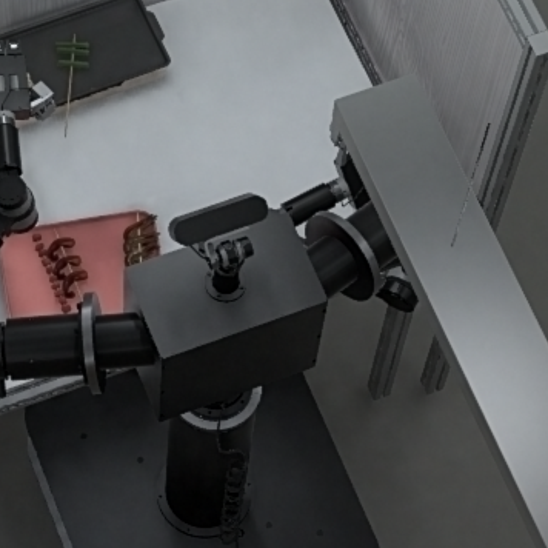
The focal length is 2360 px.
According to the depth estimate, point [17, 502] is 5.08 metres from the camera.
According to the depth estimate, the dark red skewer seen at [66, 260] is 4.49 metres from the camera.
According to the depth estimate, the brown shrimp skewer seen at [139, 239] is 4.52 metres from the camera.
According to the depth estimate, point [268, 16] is 4.76 metres from the camera.
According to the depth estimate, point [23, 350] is 3.79 metres from the camera.
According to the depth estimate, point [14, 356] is 3.79 metres from the camera.
